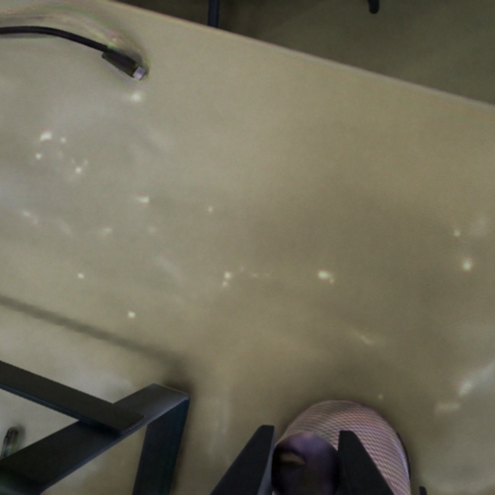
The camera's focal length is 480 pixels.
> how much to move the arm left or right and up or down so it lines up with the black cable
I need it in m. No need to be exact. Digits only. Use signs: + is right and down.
(-0.13, -0.07)
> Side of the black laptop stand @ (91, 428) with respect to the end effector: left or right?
left
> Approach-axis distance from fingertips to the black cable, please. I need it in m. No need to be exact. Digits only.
0.26
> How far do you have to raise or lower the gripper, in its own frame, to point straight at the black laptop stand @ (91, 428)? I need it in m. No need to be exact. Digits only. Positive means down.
0.09
